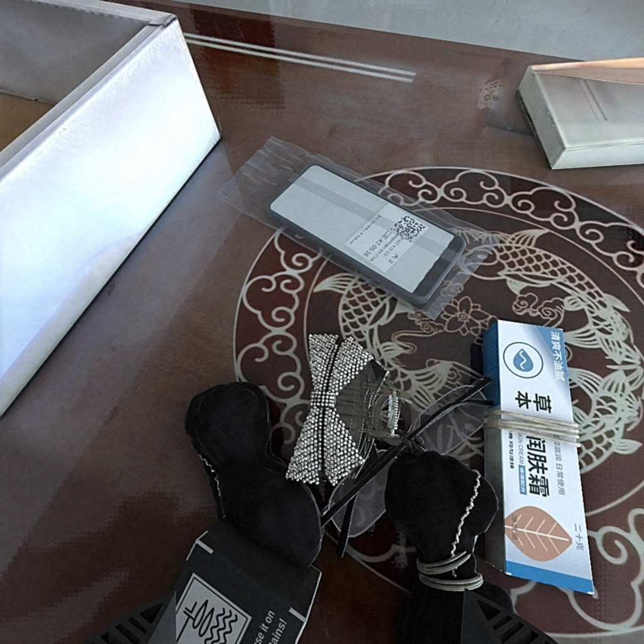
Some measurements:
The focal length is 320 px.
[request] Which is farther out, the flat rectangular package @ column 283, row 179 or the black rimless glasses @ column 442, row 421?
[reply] flat rectangular package
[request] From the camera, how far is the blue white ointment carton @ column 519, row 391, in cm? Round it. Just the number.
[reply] 20
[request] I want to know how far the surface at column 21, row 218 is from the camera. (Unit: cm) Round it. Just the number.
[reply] 21
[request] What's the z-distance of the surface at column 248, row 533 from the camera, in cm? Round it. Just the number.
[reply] 16
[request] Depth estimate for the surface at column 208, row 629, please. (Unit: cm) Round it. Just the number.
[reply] 14
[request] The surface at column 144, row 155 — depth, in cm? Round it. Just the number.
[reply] 27
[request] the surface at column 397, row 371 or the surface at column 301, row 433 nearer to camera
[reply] surface at column 301, row 433
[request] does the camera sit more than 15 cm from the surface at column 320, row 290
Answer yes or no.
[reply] Yes.
